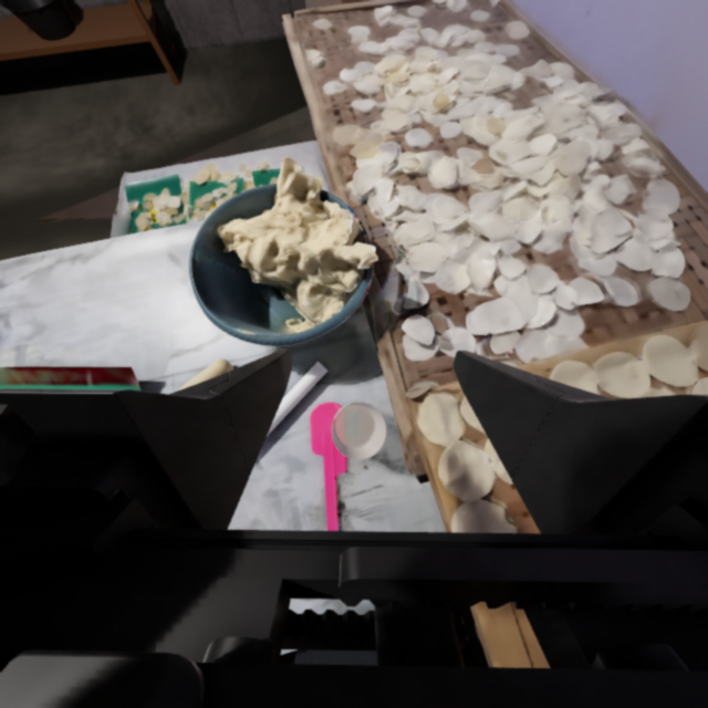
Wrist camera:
Q1. Estimate depth: the dough disc near <662, 361>.
(A) 18.3 in (B) 9.8 in
A1. B

Q2. What's the depth to the drying tray near <321, 105>?
(A) 16.6 in (B) 72.7 in (C) 34.7 in
A2. A

Q3. I'd like the distance from the camera to the off-white disc near <493, 316>.
(A) 18.7 in (B) 11.2 in
A3. B

